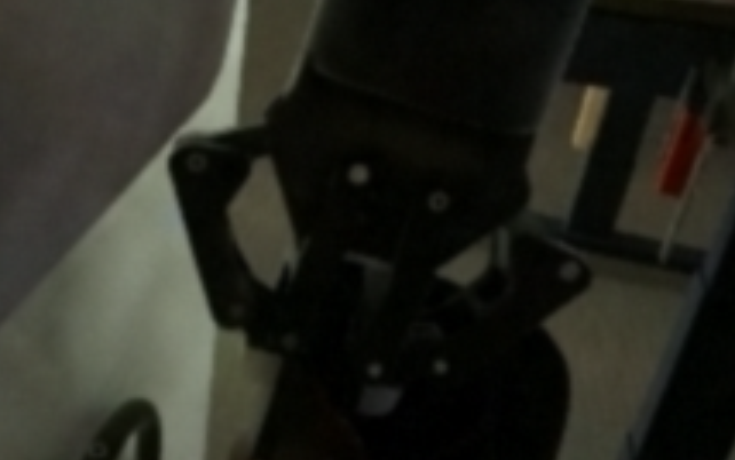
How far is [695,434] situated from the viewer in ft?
2.97

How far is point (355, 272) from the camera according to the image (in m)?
0.34

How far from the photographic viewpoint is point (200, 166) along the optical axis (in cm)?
23.5

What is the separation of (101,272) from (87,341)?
0.03m

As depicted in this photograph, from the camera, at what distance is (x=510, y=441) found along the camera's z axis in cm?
30.2

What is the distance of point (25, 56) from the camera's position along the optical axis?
69 mm

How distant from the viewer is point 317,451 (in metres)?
0.26

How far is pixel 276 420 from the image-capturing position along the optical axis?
26.7cm

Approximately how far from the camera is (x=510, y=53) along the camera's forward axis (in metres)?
0.22

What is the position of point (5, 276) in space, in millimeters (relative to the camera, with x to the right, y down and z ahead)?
(-36, 5, 78)

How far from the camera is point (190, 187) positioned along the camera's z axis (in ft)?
0.78

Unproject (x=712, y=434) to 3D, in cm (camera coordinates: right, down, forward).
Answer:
(32.3, 19.3, 90.2)

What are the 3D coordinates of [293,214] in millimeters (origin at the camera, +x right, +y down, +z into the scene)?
(-23, -5, 248)
